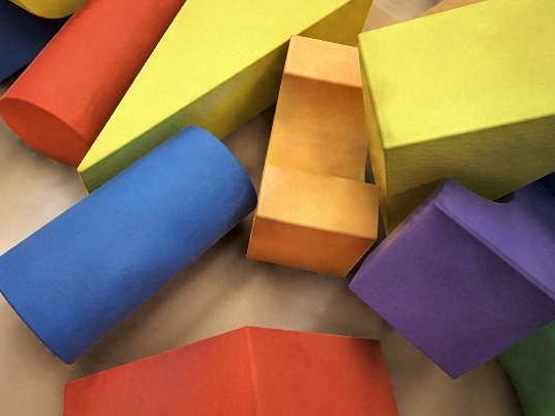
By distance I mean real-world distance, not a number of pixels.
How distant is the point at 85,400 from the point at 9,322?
0.040 metres

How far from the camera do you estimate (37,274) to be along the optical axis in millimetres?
122

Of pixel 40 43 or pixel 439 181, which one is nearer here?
pixel 439 181

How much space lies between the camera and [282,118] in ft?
0.572

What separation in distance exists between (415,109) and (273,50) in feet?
0.248

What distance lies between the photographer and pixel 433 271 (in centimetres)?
11.8

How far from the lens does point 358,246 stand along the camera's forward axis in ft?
0.481

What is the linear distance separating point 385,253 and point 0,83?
173 millimetres

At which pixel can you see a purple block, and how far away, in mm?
[473,265], 113 mm

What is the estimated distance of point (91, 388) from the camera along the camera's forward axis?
0.135 metres

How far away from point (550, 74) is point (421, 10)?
15.8 cm

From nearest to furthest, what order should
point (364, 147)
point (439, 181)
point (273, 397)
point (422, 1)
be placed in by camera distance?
point (273, 397)
point (439, 181)
point (364, 147)
point (422, 1)

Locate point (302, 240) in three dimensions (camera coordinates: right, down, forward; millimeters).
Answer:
(8, 10, 149)

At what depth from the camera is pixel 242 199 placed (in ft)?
0.497

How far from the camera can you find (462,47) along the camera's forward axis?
0.384 ft

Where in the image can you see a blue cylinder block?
[143,225]

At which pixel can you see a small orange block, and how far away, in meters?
(318,134), 0.175 meters

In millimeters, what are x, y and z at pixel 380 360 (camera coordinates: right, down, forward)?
(34, 50, 158)

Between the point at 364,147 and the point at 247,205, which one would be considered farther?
the point at 364,147

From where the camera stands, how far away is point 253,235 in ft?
0.497
